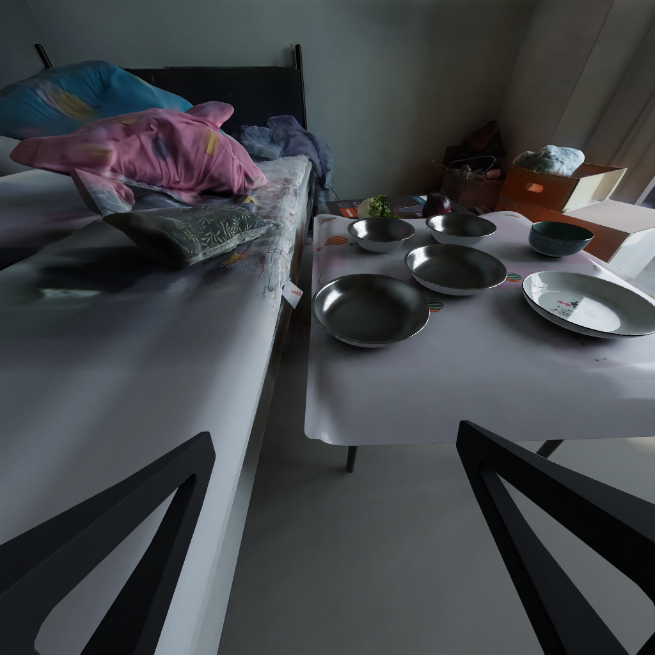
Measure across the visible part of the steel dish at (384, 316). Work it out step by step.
Real span ~ 18.3 cm
Edge pixels: (311, 310), (429, 310)
Span in pixels = 429 - 311 = 118 px
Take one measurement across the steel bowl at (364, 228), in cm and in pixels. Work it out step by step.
Real span ~ 14.6 cm
Edge pixels: (350, 234), (413, 234)
Span in pixels = 413 - 350 = 63 px
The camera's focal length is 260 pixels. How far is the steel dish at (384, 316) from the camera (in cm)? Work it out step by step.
Depth = focal length * real span / span in pixels = 260 * 18.3 / 118 = 40.3 cm
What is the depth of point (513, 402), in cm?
32.5
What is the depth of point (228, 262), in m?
0.48
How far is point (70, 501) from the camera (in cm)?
20.0
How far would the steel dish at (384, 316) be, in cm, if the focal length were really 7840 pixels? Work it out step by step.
Depth = focal length * real span / span in pixels = 7840 * 18.3 / 118 = 1215.9 cm
